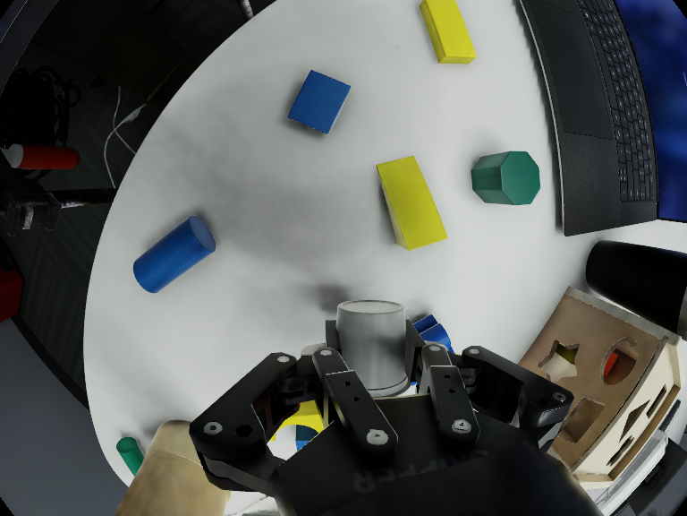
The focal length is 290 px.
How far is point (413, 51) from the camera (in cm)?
18.0
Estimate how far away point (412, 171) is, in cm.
19.3
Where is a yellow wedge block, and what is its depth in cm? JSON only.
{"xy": [404, 197], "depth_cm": 19.0}
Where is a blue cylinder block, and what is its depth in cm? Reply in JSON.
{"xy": [195, 232], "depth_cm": 16.9}
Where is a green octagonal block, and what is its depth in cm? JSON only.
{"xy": [499, 184], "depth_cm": 16.9}
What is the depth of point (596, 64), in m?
0.175
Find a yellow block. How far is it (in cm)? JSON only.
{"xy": [438, 22], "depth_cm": 16.2}
